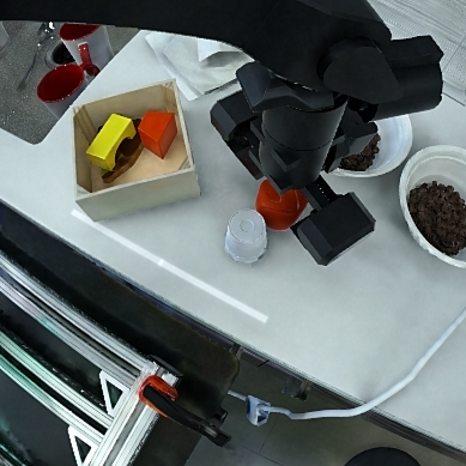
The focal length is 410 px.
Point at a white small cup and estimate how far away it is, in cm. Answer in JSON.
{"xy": [243, 230], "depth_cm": 40.3}
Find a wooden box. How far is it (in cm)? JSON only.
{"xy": [161, 96], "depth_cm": 44.5}
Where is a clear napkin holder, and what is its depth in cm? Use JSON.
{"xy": [464, 68], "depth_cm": 47.4}
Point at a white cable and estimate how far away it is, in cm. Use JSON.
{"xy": [428, 356], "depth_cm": 38.7}
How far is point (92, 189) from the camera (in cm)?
44.4
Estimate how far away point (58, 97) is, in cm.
61.0
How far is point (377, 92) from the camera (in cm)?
22.0
